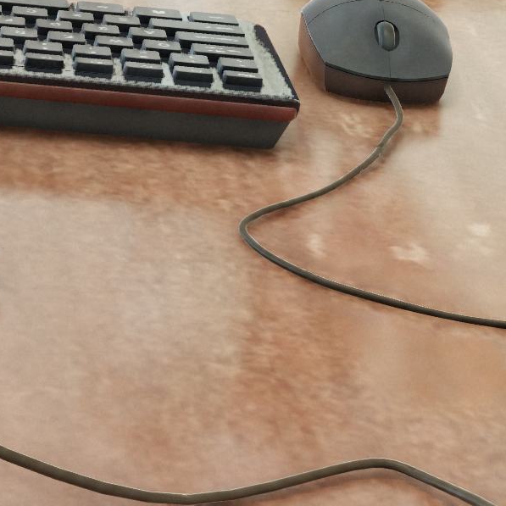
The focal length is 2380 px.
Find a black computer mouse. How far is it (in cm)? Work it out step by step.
Position in the image: (388, 46)
Edge pixels: (298, 31), (451, 49)
Size in pixels = sqrt((451 - 298)^2 + (49 - 31)^2) = 154 px
Actual size ≈ 6.6 cm
Depth = focal length * actual size / size in pixels = 2380 * 6.6 / 154 = 102.0 cm
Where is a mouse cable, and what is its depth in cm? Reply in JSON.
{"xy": [397, 124], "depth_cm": 93.5}
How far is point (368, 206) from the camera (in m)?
0.87
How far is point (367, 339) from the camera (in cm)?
76.0
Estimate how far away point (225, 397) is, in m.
0.71
